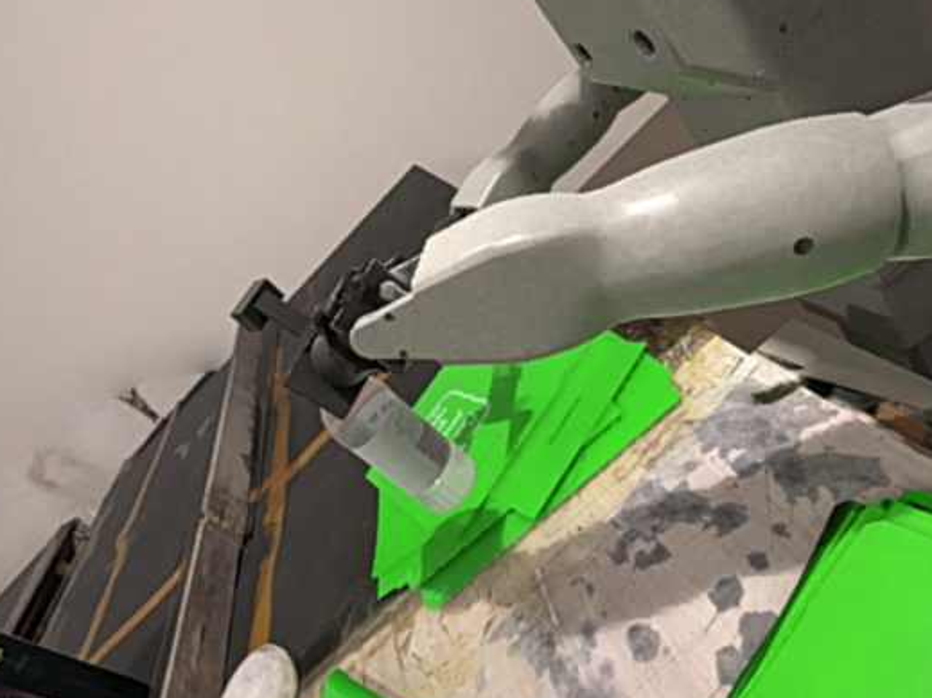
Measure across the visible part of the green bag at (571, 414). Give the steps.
Actual size ≈ 29.0 cm
Edge pixels: (510, 507), (621, 341)
Size in the image = √((621 - 510)² + (507 - 341)²) = 200 px
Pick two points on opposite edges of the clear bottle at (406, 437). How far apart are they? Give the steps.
Actual size ≈ 7.7 cm
Edge pixels: (378, 469), (423, 418)
Size in the image = √((423 - 378)² + (469 - 418)²) = 68 px
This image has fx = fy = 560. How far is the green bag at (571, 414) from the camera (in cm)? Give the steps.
Depth = focal length × actual size / size in the image = 560 × 29.0 / 200 = 81.2 cm
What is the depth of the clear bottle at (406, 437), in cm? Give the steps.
Depth = focal length × actual size / size in the image = 560 × 7.7 / 68 = 63.4 cm
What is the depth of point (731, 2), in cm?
45.7
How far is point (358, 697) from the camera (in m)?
0.726
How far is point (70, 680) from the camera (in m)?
1.131
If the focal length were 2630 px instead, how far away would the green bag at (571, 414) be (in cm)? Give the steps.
Depth = focal length × actual size / size in the image = 2630 × 29.0 / 200 = 381.4 cm
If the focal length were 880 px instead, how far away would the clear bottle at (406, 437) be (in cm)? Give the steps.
Depth = focal length × actual size / size in the image = 880 × 7.7 / 68 = 99.6 cm
